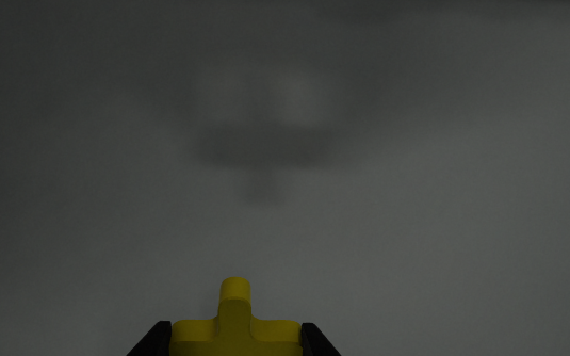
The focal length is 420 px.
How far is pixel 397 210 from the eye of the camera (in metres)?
0.147

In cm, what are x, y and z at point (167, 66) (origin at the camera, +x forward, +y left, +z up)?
(12.3, 3.5, 3.3)

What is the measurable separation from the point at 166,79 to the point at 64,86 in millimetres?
30

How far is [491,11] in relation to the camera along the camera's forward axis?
128 mm

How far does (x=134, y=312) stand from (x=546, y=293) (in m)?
0.152

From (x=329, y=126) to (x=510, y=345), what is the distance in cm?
11.7

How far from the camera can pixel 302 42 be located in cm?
12.5

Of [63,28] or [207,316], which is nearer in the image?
[63,28]

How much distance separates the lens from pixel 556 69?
136mm

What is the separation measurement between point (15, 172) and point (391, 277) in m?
0.132

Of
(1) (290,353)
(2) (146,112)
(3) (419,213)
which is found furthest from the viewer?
(3) (419,213)

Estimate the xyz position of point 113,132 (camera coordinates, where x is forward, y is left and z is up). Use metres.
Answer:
(0.128, 0.053, 0.014)

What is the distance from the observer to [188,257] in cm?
14.4

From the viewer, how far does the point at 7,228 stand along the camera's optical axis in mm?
134

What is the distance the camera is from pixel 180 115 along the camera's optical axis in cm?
12.8

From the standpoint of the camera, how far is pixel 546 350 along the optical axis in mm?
174

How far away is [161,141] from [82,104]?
25 millimetres

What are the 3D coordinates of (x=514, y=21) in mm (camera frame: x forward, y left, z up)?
(130, -66, 45)

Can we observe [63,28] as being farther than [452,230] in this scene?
No

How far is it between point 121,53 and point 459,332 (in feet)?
0.511

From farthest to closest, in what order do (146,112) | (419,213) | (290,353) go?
(419,213) → (146,112) → (290,353)

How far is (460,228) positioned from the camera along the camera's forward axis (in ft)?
0.496

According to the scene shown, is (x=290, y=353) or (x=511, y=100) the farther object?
(x=511, y=100)
